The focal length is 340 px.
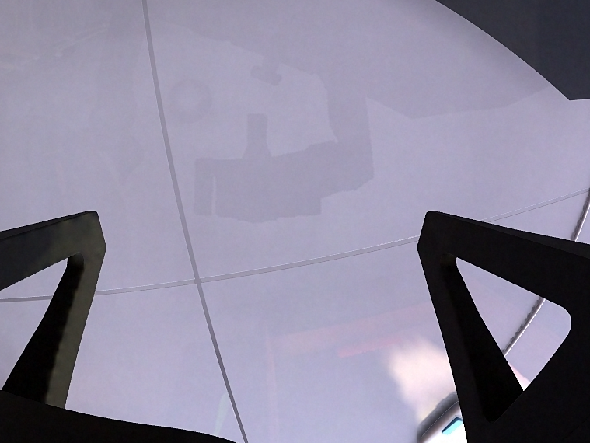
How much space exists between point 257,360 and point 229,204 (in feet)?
0.385

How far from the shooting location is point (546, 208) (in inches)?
9.50

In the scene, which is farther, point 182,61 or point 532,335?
point 532,335

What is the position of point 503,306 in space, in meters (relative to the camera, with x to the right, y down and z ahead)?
(0.182, 0.076, 0.256)

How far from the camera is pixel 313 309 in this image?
233mm

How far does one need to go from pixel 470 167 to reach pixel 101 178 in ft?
0.838

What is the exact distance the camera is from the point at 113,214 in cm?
20.3

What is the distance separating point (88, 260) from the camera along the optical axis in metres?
0.083

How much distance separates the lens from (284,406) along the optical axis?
9.90 inches

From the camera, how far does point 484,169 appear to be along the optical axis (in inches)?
8.89

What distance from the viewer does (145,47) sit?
0.182 meters

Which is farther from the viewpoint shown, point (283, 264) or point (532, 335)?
point (532, 335)

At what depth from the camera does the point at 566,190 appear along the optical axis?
0.791 feet

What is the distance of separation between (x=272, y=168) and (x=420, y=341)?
0.585ft

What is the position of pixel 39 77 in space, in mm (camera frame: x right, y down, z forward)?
(-176, -99, 175)

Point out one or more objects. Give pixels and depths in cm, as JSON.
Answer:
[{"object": "white cord switch", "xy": [428, 439], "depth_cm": 26.9}]

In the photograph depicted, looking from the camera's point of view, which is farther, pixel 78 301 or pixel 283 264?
pixel 283 264

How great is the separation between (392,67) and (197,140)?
0.445ft
